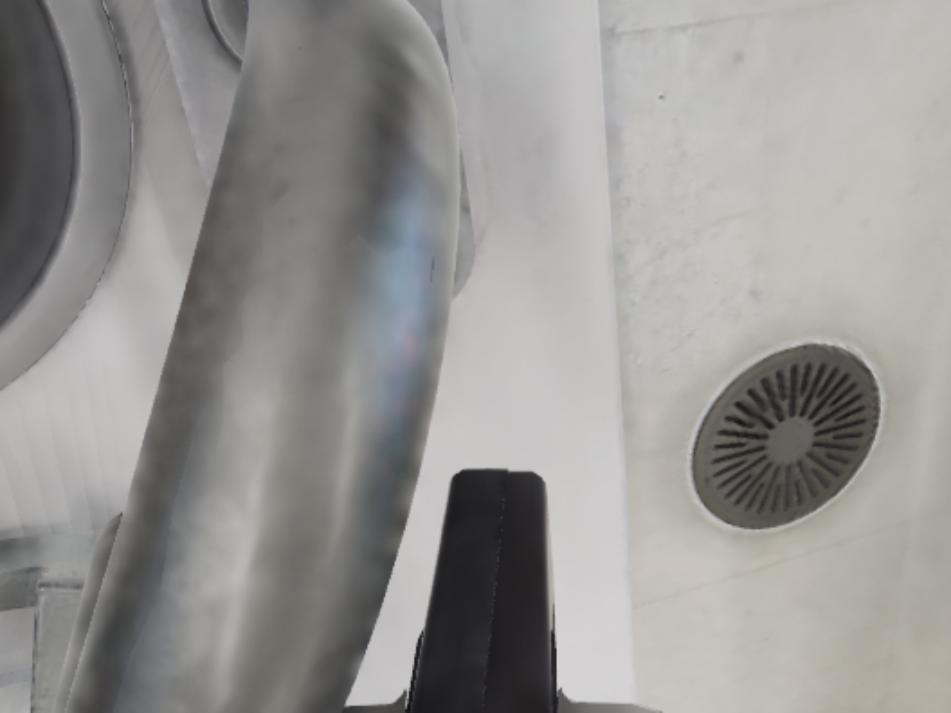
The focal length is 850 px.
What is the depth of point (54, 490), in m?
0.216
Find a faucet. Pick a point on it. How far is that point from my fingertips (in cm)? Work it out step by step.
Where the fingertips would meet: at (501, 530), depth ≈ 10.2 cm
Faucet: at (152, 708), depth ≈ 5.5 cm
Ahead = object depth − fingertip depth = 5.5 − 10.2 = -4.7 cm
Right of the fingertips ≈ -1.9 cm
Down from the fingertips ≈ 0.0 cm
Distance = √(ahead² + right² + down²) = √((-4.7)² + (-1.9)² + 0.0²) = 5.1 cm
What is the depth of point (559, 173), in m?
0.224
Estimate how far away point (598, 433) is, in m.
0.263
